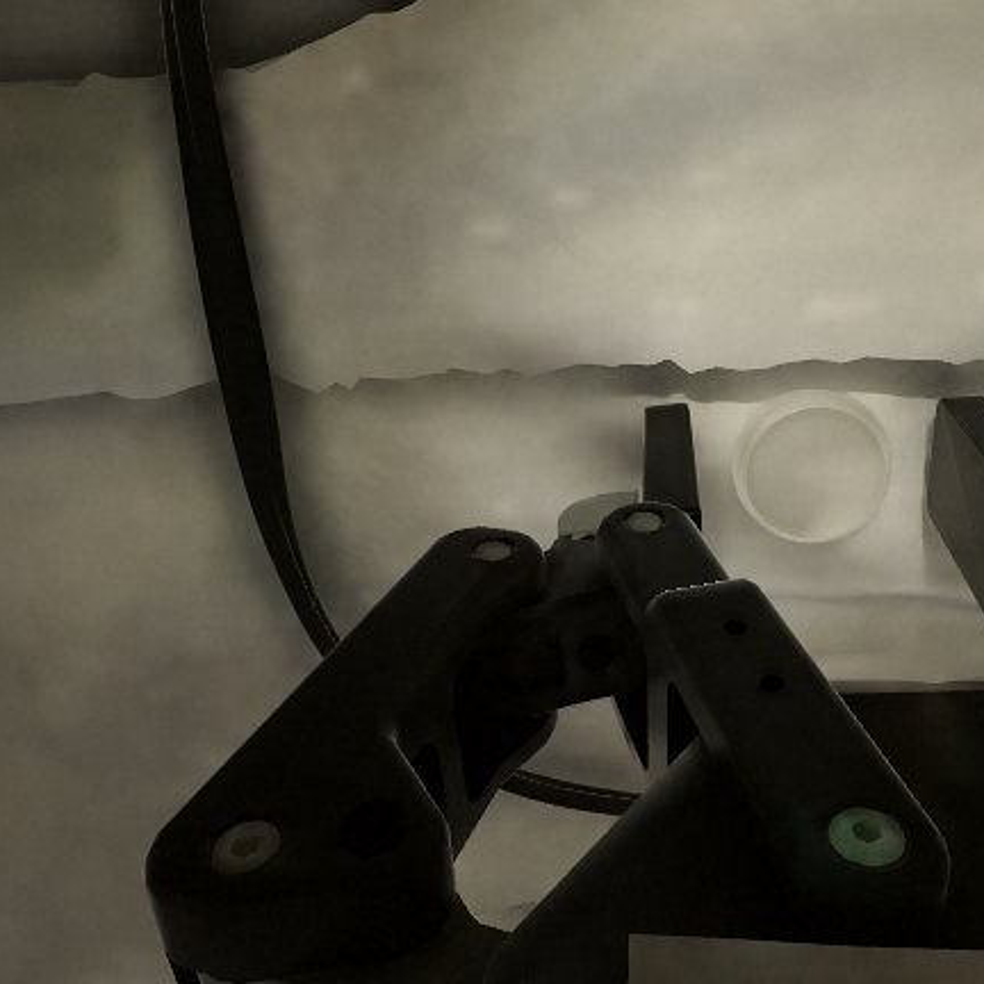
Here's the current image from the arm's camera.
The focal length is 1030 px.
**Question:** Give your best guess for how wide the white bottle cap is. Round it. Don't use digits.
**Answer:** one inch

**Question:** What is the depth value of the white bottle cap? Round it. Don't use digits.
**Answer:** seven inches

